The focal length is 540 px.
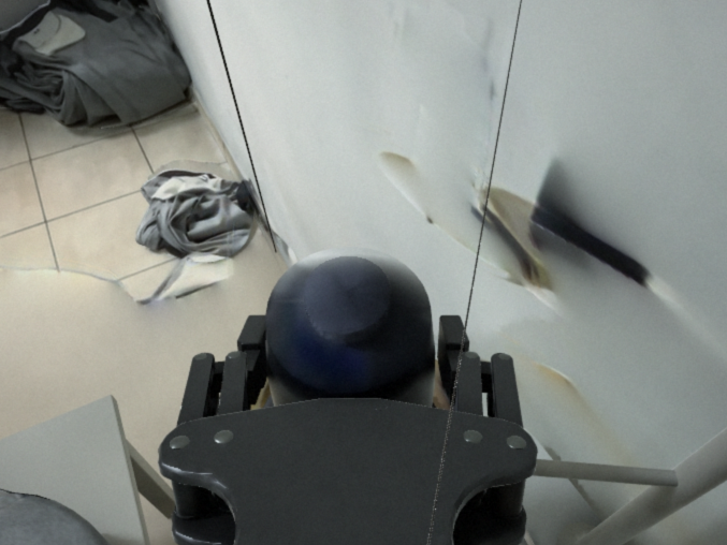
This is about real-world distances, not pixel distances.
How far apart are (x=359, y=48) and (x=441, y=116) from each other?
15.6 centimetres

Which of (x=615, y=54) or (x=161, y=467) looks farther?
(x=615, y=54)

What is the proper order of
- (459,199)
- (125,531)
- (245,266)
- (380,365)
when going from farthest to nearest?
(245,266)
(125,531)
(459,199)
(380,365)

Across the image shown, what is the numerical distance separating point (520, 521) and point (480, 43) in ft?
1.025

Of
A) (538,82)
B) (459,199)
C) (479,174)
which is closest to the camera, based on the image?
(538,82)

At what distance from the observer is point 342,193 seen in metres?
0.773

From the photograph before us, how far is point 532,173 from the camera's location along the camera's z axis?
35.8cm

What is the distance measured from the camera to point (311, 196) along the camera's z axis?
0.947m

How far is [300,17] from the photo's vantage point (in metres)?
0.670

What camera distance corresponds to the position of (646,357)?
1.050 ft

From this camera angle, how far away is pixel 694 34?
225mm

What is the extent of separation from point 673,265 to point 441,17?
0.236m

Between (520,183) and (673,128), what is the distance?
12.9cm

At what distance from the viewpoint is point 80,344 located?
4.693ft

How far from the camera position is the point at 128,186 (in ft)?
5.930

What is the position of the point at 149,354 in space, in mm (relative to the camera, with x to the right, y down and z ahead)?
(-554, 213, 1412)

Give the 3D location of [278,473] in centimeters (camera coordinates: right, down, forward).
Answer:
(-1.9, 4.4, 12.0)

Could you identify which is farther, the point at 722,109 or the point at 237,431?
the point at 722,109

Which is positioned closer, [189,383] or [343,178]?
[189,383]

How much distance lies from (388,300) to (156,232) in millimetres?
1566

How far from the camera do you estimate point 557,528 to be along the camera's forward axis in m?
0.402

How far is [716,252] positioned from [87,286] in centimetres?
160.8

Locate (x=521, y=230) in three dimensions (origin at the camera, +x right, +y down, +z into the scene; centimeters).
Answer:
(11.5, -3.1, 39.3)
